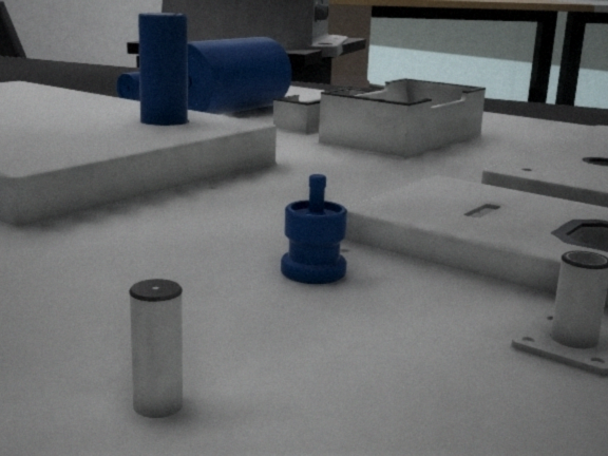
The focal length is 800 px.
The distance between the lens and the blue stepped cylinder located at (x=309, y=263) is 17.3 cm.
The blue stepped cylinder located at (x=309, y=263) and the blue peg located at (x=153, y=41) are 12.2 cm apart.
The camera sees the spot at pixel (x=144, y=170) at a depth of 23.0 cm.
